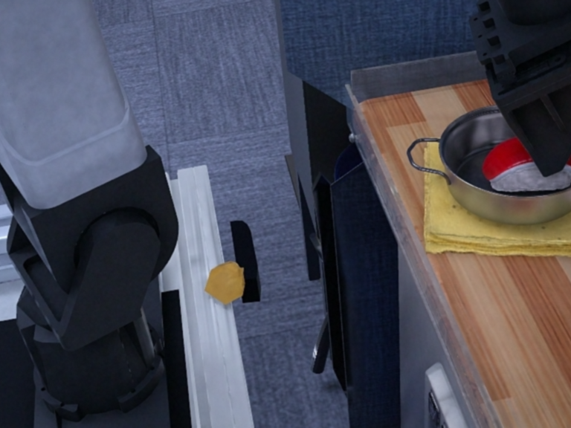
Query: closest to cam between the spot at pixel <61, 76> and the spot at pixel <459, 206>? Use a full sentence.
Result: Between the spot at pixel <61, 76> and the spot at pixel <459, 206>, the one that comes first in depth is the spot at pixel <61, 76>.
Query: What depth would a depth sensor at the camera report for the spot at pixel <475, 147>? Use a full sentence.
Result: In this image, the depth of the spot at pixel <475, 147> is roughly 60.8 centimetres.
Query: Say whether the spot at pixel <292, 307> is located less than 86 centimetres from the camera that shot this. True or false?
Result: false
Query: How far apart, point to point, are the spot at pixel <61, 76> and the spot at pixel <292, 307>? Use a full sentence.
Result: The vector from the spot at pixel <61, 76> to the spot at pixel <292, 307> has a length of 92.9 centimetres.
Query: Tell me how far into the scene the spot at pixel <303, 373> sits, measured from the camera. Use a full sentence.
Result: The camera depth at the spot at pixel <303, 373> is 116.1 centimetres.
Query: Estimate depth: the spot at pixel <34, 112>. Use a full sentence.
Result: The range from the camera to the spot at pixel <34, 112> is 34.9 centimetres.
